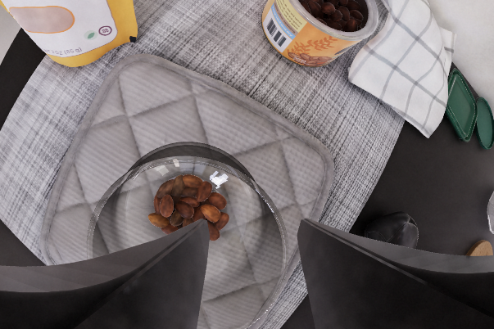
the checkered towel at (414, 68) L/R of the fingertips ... right
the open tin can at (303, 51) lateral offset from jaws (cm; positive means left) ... -4.4
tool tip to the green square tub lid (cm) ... 38.8
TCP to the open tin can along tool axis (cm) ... 13.9
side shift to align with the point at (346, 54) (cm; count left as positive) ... -10.1
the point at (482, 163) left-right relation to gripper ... right
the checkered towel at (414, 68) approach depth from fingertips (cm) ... 15.5
